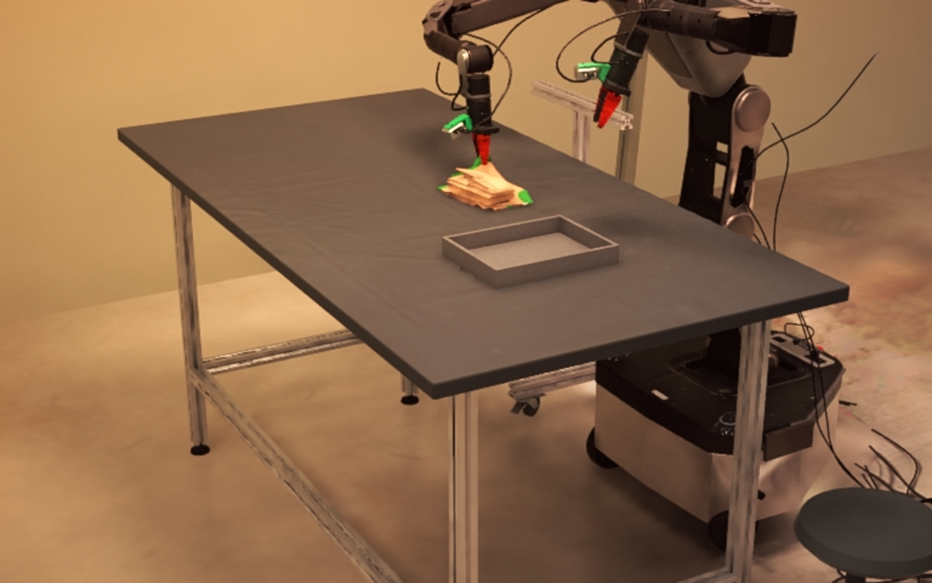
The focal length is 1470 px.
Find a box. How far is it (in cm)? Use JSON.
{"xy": [503, 250], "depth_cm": 295.2}
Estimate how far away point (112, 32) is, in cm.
485.6
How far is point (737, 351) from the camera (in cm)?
375.8
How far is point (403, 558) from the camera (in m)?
3.609
